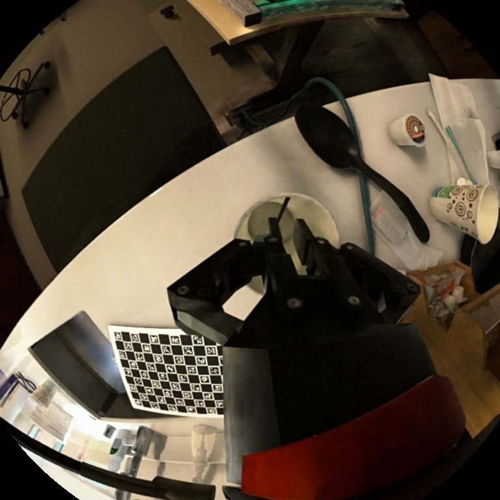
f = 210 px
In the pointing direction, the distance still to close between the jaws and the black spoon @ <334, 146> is 4.4 inches.
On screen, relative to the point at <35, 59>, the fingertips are lower.
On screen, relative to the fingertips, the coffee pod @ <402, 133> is higher.
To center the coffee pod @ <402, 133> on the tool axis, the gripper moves 7.0 inches right and 4.2 inches up.
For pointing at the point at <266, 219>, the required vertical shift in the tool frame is down.
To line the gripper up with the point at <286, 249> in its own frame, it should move 0.6 inches right and 2.1 inches down.
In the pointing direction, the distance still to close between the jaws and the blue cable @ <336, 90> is 5.2 inches.
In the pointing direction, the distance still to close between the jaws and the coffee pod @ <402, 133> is 3.6 inches.
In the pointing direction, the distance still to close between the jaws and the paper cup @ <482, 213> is 1.1 inches.
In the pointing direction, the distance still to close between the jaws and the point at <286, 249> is 2.3 inches.
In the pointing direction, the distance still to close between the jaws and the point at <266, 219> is 3.2 inches.
